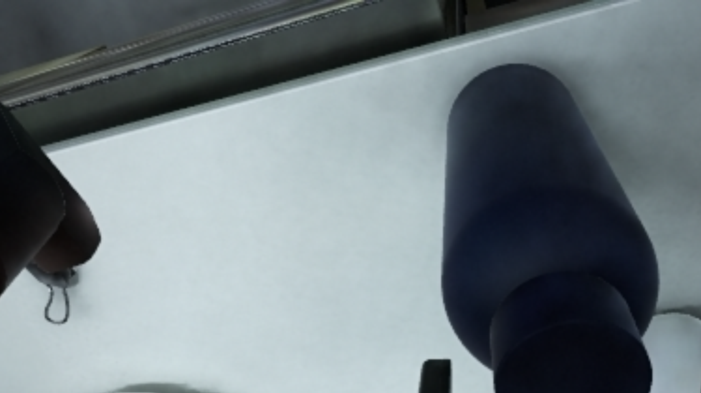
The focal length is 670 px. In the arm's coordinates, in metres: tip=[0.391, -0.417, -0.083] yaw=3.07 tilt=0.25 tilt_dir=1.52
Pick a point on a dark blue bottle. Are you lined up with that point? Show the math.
Dark blue bottle: at (498, 141)
Spot straight below the gripper: (566, 367)
Offset right in the image ≈ -0.013 m
Offset up in the image ≈ 0.026 m
Image right, in the arm's axes = (cos(yaw), sin(yaw)) = (cos(3.07), sin(3.07)) = (-0.997, 0.072)
Image up, in the arm's axes = (-sin(yaw), cos(yaw)) = (-0.072, -0.997)
Move = offset right × image right + offset up × image up = -0.013 × (-0.997, 0.072) + 0.026 × (-0.072, -0.997) = (0.011, -0.027) m
New position = tip + move = (0.391, -0.417) + (0.011, -0.027) = (0.402, -0.444) m
Length of the move = √(0.011² + (-0.027)²) = 0.029 m
Lined up (within 0.02 m)? 0.029 ≥ 0.02, so no
